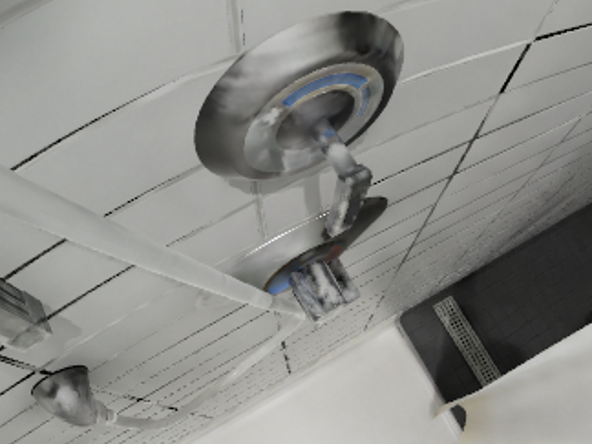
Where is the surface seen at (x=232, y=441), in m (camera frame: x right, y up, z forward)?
(-0.192, -0.589, 1.286)

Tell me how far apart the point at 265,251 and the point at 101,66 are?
26.5cm

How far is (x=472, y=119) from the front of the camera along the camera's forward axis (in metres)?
0.426

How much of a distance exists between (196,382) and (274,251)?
412mm

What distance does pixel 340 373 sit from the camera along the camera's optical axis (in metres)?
1.361

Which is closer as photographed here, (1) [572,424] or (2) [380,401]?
(1) [572,424]

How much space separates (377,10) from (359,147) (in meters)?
0.138

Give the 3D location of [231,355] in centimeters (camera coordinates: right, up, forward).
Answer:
(-10.0, -19.3, 72.3)

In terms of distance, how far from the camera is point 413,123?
37.8cm

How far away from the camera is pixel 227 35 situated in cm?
21.1

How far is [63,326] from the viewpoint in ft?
1.150

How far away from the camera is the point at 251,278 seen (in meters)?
0.445

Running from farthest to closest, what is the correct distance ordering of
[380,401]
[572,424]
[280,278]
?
[380,401]
[572,424]
[280,278]

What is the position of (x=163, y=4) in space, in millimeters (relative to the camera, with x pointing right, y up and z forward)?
(-53, 83, 179)

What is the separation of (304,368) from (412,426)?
35.2cm

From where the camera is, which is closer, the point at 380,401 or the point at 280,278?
the point at 280,278

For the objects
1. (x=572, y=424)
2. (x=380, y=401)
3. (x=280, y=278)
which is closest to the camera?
(x=280, y=278)

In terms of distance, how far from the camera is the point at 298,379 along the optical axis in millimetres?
1346

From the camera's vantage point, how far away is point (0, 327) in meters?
0.254

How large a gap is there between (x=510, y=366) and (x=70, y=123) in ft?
4.759

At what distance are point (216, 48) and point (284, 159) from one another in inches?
3.88

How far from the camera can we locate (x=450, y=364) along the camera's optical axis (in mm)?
1363
